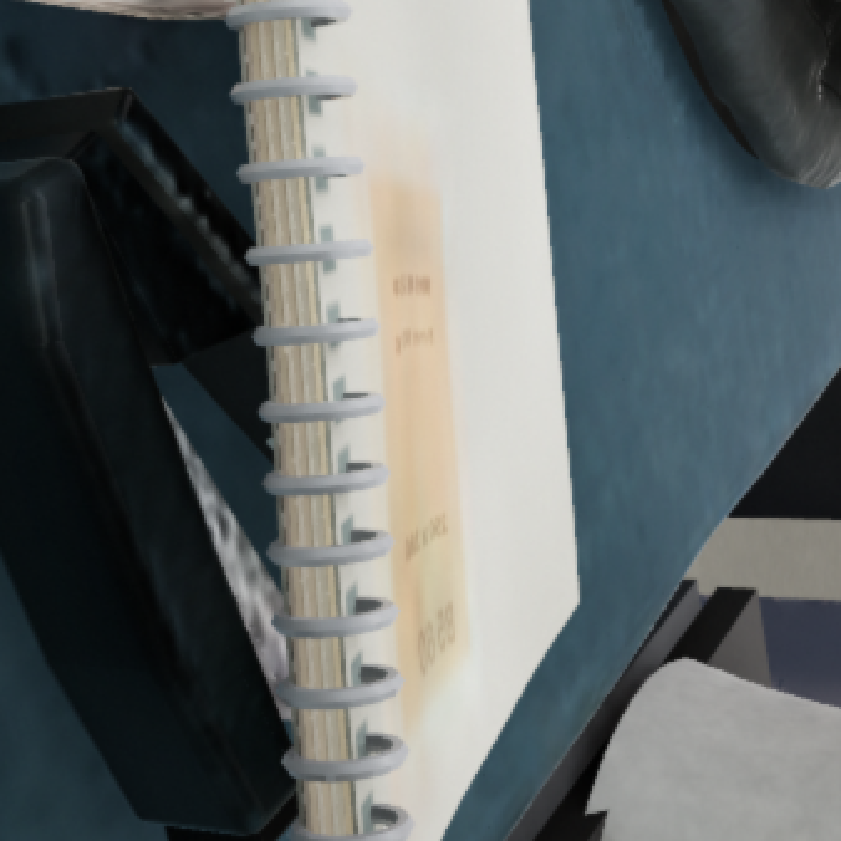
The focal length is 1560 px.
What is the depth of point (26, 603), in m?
0.23
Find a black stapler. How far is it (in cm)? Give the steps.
Pixel: (128, 227)
Edge pixels: (59, 94), (150, 823)
Size in the image = √((150 - 59)² + (823 - 94)²) = 735 px
Physical size ≈ 11.3 cm
Distance from the camera = focal length · physical size / size in the image = 1560 · 11.3 / 735 = 24.0 cm
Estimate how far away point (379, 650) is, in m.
0.21
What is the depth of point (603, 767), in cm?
38.9
